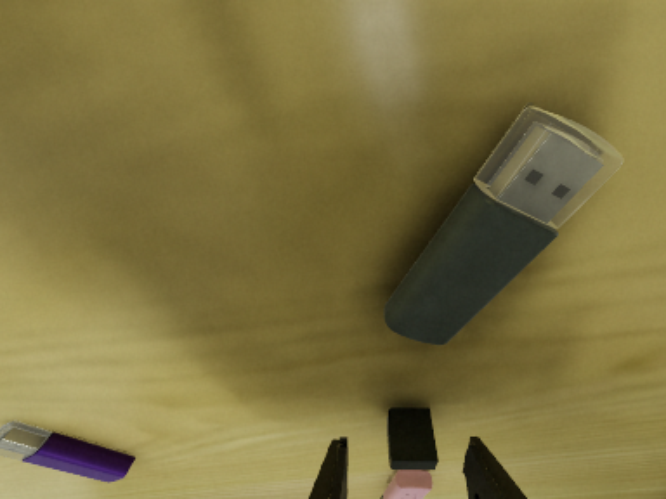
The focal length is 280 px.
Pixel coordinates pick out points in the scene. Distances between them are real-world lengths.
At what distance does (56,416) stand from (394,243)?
160 millimetres

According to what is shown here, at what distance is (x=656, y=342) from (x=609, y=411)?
46mm

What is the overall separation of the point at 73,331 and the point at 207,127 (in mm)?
81

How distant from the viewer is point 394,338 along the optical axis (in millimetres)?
81

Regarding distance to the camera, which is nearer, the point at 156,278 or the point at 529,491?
the point at 156,278

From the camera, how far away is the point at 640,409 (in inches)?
3.66

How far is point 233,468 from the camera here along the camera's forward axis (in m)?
0.16

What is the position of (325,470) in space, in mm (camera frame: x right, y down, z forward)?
(-1, 64, 82)

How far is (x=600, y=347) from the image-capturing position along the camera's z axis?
74mm

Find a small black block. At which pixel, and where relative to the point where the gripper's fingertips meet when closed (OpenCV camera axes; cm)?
[404,432], offset (0.1, -0.3, 0.5)

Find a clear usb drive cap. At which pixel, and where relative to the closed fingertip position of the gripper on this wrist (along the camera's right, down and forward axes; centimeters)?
(554, 177), offset (1.0, -8.1, -5.3)

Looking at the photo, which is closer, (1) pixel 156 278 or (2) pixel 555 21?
(2) pixel 555 21

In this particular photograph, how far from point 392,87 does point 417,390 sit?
9.7 cm

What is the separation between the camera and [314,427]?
4.81 inches

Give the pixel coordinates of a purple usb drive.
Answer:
(115, 463)

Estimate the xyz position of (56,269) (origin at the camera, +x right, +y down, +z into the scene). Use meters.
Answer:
(-0.065, 0.005, 0.078)

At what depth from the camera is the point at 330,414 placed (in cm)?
11.4

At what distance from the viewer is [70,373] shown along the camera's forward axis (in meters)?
0.11

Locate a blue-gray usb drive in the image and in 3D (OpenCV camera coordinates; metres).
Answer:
(422, 312), at (0.021, 0.014, 0.060)

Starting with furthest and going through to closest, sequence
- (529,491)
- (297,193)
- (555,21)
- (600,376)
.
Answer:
1. (529,491)
2. (600,376)
3. (297,193)
4. (555,21)

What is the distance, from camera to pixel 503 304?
68mm
